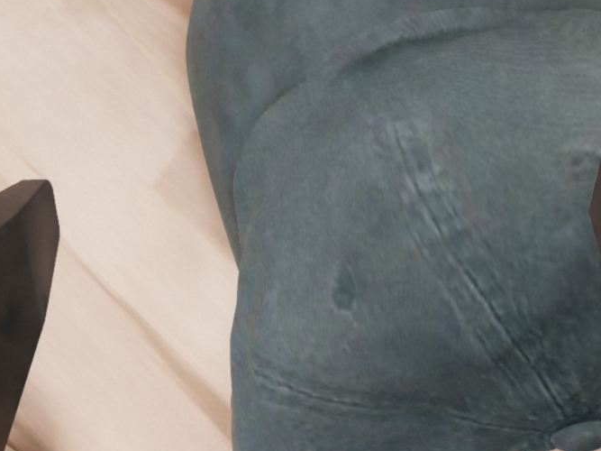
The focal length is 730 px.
> In the actual world, the spot at pixel (29, 224) is how far from the spot at pixel (77, 191) (centimetres)? Just the number.
23.7
> How far is the spot at pixel (77, 191) from me, looking through this camera (centimetres)? Just the number.
32.1
> quick check: the spot at pixel (308, 341) or the spot at pixel (115, 188) closer to cam?
spot at pixel (308, 341)
> Is the spot at pixel (378, 156) less than 8.1 centimetres away from where the picture was taken? Answer yes or no.
no
